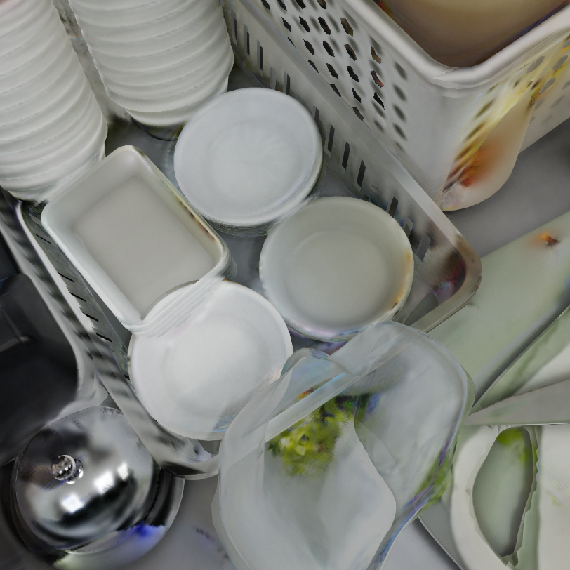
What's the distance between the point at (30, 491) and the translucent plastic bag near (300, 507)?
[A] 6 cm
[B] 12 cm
[B] 12 cm
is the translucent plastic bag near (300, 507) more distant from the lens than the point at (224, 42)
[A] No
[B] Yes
[A] No
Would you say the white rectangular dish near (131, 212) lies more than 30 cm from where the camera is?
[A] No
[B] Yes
[B] Yes
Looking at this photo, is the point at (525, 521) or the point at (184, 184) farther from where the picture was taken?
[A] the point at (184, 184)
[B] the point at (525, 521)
[A] the point at (184, 184)
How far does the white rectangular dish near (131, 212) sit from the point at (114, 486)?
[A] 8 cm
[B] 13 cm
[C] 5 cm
[B] 13 cm
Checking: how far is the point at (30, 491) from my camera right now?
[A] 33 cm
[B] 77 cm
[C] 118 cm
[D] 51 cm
[A] 33 cm
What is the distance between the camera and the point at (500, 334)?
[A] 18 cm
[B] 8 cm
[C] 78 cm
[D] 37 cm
[D] 37 cm
